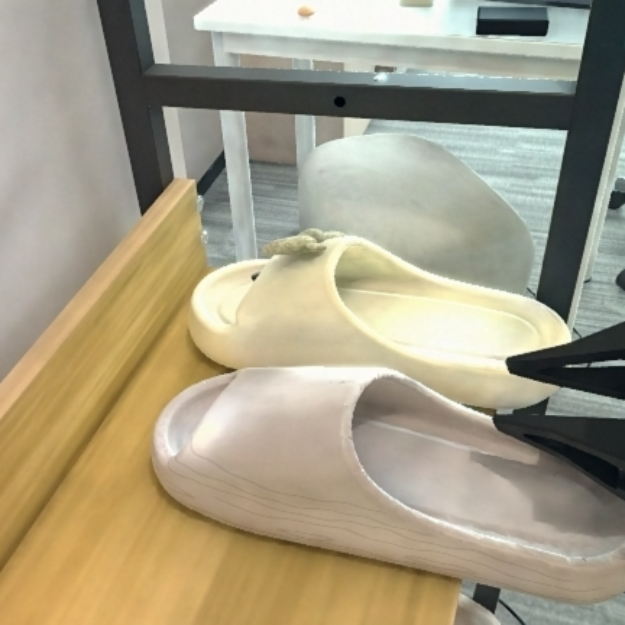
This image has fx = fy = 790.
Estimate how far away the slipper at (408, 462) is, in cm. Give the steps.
True span: about 9.8 cm
Endpoints: (386, 561), (426, 386)
Apparent span = sqrt((426 - 386)^2 + (561 - 386)^2) = 180 px
Depth = focal length * true span / apparent span = 790 * 9.8 / 180 = 43.0 cm
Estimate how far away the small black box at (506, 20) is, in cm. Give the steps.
True span: about 11.2 cm
Endpoints: (475, 20), (549, 20)
Apparent span = 549 - 475 = 74 px
Depth = focal length * true span / apparent span = 790 * 11.2 / 74 = 119.6 cm
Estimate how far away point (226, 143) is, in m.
1.64
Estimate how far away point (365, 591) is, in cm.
40.3
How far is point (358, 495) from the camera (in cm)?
38.7
